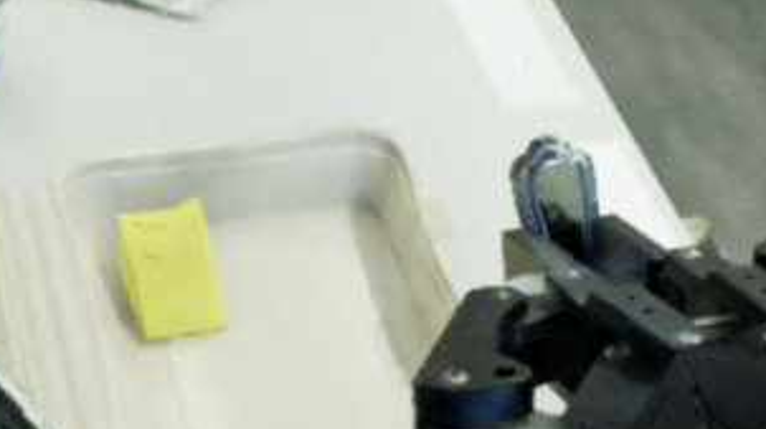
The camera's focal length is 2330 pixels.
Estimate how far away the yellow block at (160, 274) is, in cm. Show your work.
Physical size ~ 3.2 cm
Endpoints: (124, 282), (212, 263)
Size in the image = sqrt((212 - 124)**2 + (282 - 263)**2) = 90 px
Distance = focal length * physical size / size in the image = 2330 * 3.2 / 90 = 82.8 cm
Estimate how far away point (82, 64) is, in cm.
98.1
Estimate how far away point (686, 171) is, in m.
2.507
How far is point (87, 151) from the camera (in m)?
0.929
